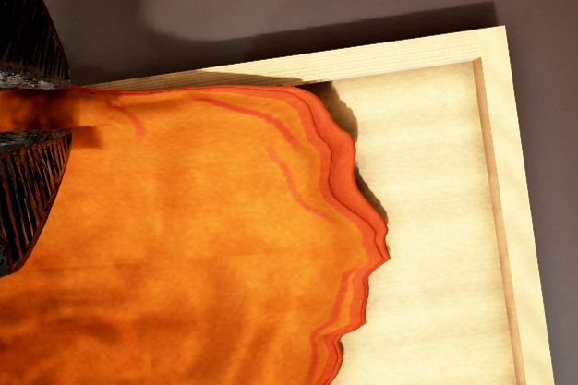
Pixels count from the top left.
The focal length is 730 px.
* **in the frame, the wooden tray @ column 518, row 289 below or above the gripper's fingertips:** below
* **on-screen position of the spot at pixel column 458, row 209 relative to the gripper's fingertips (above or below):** below
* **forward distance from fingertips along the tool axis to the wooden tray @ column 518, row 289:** 3.1 cm
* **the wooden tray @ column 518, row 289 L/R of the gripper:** right
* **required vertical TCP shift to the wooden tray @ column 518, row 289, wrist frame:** down: 5.3 cm
